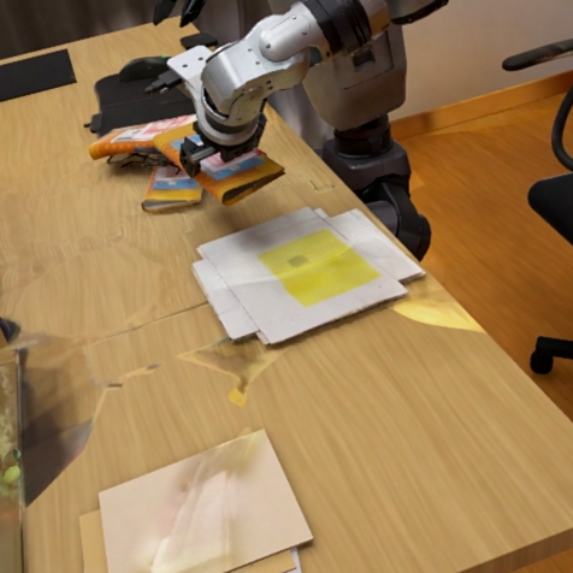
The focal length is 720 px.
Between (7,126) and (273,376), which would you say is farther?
(7,126)

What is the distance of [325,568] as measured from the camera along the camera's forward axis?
1.673 ft

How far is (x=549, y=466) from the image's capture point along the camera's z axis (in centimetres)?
55.6

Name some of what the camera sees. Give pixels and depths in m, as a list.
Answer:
- black desk mat (9, 82): 1.537 m

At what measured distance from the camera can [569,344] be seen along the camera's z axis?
162.8 centimetres

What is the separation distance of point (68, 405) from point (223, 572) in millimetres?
254

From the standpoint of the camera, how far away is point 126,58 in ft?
5.128

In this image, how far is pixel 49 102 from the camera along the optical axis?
1.398m

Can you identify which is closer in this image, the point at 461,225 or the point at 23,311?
the point at 23,311

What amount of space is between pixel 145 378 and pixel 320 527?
246 millimetres

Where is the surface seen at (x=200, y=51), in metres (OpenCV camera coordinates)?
(-0.092, -0.250, 0.756)

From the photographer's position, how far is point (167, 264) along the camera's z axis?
0.859 meters

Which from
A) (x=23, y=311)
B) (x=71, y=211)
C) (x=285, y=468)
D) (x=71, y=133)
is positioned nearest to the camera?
(x=285, y=468)

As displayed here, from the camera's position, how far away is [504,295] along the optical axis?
194.8cm

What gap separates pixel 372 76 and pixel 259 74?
371mm

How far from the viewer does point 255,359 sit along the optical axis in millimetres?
699

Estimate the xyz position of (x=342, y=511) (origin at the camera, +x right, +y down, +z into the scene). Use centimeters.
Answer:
(4.2, 16.9, 54.7)

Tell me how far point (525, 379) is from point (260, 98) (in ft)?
1.133
